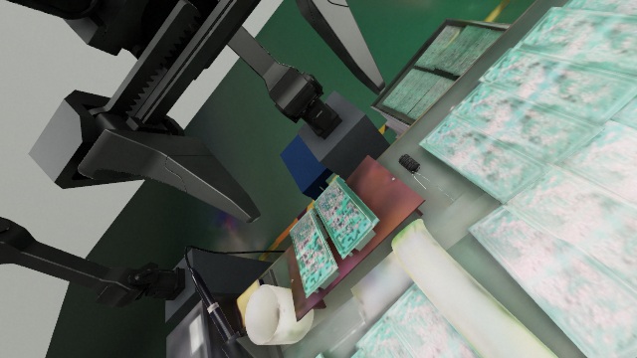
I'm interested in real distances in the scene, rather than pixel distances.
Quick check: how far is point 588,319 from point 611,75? around 25.4 cm
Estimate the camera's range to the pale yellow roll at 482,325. around 23.5 cm
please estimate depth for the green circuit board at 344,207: around 36.2 cm
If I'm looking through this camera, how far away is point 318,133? around 52.4 cm
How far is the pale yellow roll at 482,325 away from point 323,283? around 17.8 cm
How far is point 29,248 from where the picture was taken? around 48.2 cm
